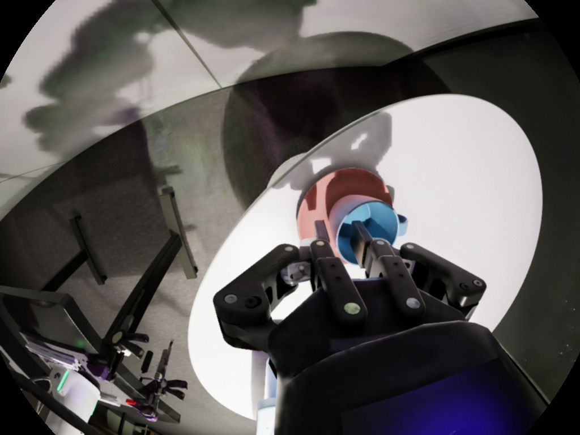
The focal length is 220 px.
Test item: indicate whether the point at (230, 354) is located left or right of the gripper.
left
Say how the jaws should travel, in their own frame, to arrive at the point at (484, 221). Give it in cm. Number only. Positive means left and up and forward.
[-26.6, -2.5, 8.3]
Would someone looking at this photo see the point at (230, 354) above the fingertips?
no
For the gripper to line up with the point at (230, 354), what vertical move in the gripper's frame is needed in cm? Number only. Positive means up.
-20.5
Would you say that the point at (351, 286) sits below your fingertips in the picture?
yes
